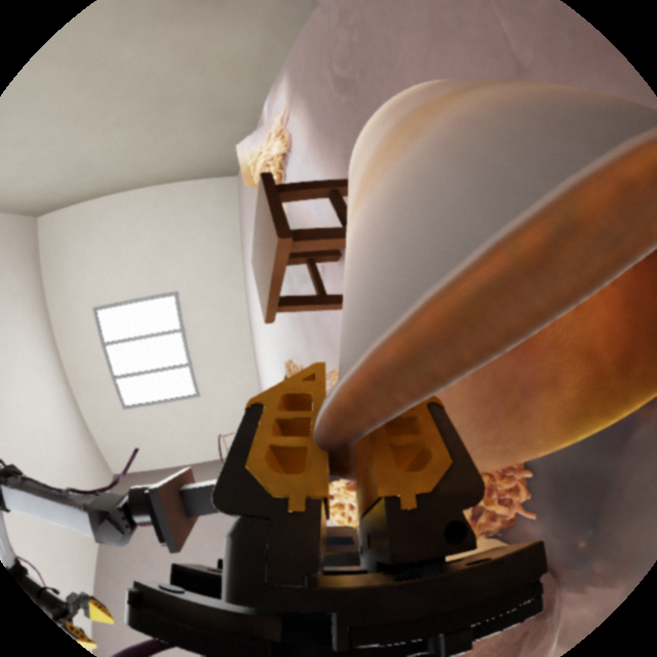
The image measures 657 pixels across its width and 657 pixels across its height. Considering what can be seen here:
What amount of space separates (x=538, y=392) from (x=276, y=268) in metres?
0.441

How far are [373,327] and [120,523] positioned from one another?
424mm

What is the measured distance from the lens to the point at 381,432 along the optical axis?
72 millimetres

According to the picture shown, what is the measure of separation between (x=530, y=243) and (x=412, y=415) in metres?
0.065

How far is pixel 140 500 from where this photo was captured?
0.861 ft

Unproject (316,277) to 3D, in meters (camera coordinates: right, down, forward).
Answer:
(-0.032, -0.136, 0.735)

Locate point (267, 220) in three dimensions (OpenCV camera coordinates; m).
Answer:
(-0.113, -0.200, 0.477)

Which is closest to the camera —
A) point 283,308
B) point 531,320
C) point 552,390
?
point 531,320

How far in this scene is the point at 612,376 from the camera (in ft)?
0.450

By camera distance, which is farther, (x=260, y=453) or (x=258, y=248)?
(x=258, y=248)

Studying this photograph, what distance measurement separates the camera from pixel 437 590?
0.033 m

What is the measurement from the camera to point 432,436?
0.226 ft

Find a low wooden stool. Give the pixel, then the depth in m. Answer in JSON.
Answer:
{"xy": [309, 245], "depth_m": 0.479}

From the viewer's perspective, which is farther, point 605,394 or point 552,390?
point 552,390

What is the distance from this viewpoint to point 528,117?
0.125ft

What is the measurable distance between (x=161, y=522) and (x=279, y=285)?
1.488 feet

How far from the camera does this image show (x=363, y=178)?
0.395ft

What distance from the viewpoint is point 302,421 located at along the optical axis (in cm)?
7.9
